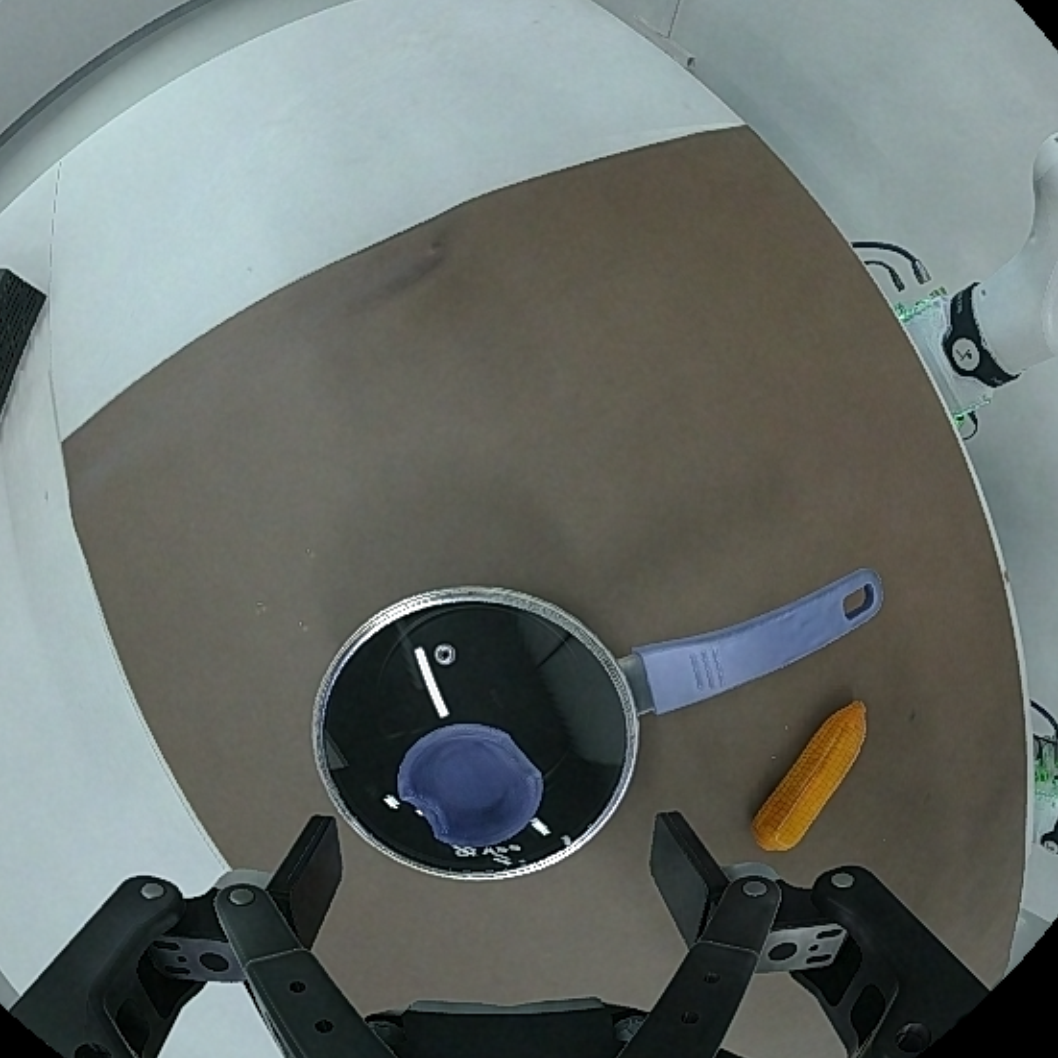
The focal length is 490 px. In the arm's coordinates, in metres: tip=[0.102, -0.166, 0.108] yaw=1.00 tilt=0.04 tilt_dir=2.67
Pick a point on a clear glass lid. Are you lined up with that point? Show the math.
Clear glass lid: at (471, 721)
Spot straight below the gripper: (494, 743)
Error right in the image ≈ -0.010 m
Error up in the image ≈ 0.003 m
Image right, in the arm's axes = (cos(yaw), sin(yaw)) = (cos(1.00), sin(1.00)) = (0.540, 0.841)
Image up, in the arm's axes = (-sin(yaw), cos(yaw)) = (-0.841, 0.540)
Move = error right × image right + error up × image up = -0.010 × (0.540, 0.841) + 0.003 × (-0.841, 0.540) = (-0.008, -0.007) m
Target = tip + move = (0.102, -0.166) + (-0.008, -0.007) = (0.094, -0.173) m
Length of the move = √((-0.008)² + (-0.007)²) = 0.011 m
Lined up (within 0.02 m)? 0.011 < 0.02, so yes
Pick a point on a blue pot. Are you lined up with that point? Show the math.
Blue pot: at (742, 653)
Spot straight below the gripper: (494, 743)
Error right in the image ≈ 0.134 m
Error up in the image ≈ 0.025 m
Image right, in the arm's axes = (cos(yaw), sin(yaw)) = (cos(1.00), sin(1.00)) = (0.540, 0.841)
Image up, in the arm's axes = (-sin(yaw), cos(yaw)) = (-0.841, 0.540)
Move = error right × image right + error up × image up = 0.134 × (0.540, 0.841) + 0.025 × (-0.841, 0.540) = (0.051, 0.126) m
Target = tip + move = (0.102, -0.166) + (0.051, 0.126) = (0.153, -0.040) m
Length of the move = √(0.051² + 0.126²) = 0.136 m
Lined up (within 0.02 m)? 0.136 ≥ 0.02, so no
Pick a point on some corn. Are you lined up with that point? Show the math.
Corn: at (841, 736)
Spot straight below the gripper: (494, 743)
Error right in the image ≈ 0.266 m
Error up in the image ≈ -0.068 m
Image right, in the arm's axes = (cos(yaw), sin(yaw)) = (cos(1.00), sin(1.00)) = (0.540, 0.841)
Image up, in the arm's axes = (-sin(yaw), cos(yaw)) = (-0.841, 0.540)
Move = error right × image right + error up × image up = 0.266 × (0.540, 0.841) + (-0.068) × (-0.841, 0.540) = (0.201, 0.187) m
Target = tip + move = (0.102, -0.166) + (0.201, 0.187) = (0.303, 0.021) m
Length of the move = √(0.201² + 0.187²) = 0.275 m
Lined up (within 0.02 m)? 0.275 ≥ 0.02, so no
